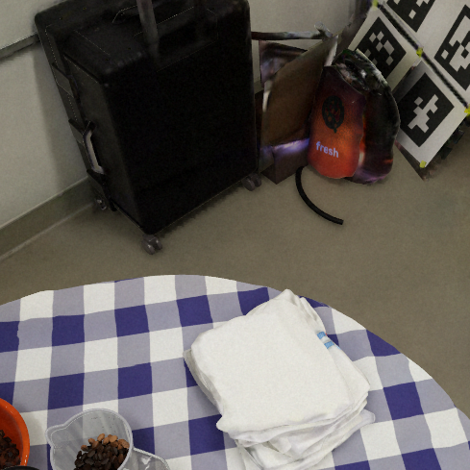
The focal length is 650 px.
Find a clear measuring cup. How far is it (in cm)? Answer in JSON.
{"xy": [70, 434], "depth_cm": 69.5}
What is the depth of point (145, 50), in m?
1.382
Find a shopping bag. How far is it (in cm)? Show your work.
Position in the image: (343, 140)
Opposite edges: (343, 178), (366, 56)
Size in pixels = √((366 - 343)² + (178 - 56)²) = 124 px
Physical size ≈ 37.3 cm
Distance from the camera = focal length · physical size / size in pixels = 650 · 37.3 / 124 = 195.5 cm
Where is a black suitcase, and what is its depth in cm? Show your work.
Position in the image: (190, 59)
Opposite edges: (63, 105), (251, 41)
Size in pixels = √((251 - 63)² + (105 - 41)²) = 199 px
Physical size ≈ 49.0 cm
Distance from the camera = focal length · physical size / size in pixels = 650 · 49.0 / 199 = 160.1 cm
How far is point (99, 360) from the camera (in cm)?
82.1
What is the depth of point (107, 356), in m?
0.826
